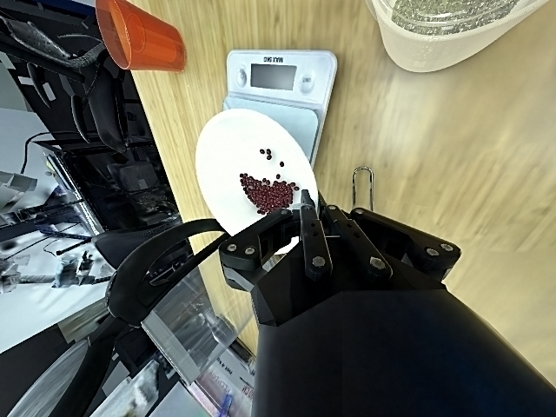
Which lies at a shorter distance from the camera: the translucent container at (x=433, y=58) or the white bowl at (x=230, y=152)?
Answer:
The translucent container
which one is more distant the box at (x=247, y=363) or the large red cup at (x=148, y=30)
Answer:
The box
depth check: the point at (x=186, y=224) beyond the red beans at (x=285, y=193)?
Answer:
Yes
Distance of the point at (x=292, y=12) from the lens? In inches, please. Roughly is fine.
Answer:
7 inches
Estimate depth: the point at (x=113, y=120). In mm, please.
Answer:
1012 millimetres
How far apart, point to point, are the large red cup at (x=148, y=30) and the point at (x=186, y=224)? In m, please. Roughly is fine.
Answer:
0.27 metres
